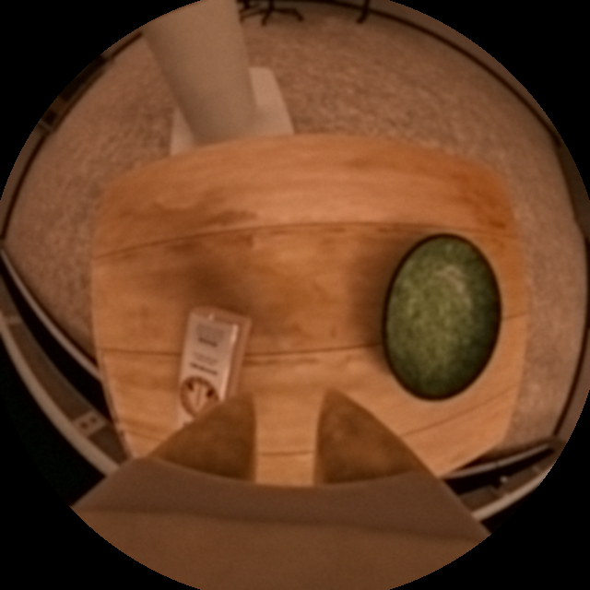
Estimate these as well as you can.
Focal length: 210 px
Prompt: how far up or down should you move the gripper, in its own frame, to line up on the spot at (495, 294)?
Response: Up: 0.079 m.

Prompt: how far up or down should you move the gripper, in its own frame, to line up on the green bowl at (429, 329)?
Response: Up: 0.035 m.

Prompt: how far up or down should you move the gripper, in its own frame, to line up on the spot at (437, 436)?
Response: Down: 0.151 m.

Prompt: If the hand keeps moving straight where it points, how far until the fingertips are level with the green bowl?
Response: 0.104 m.

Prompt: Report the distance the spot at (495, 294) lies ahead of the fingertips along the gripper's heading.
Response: 0.065 m.

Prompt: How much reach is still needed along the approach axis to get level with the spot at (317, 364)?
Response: 0.111 m.

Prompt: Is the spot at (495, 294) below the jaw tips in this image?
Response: No.

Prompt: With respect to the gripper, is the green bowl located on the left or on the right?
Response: Right.

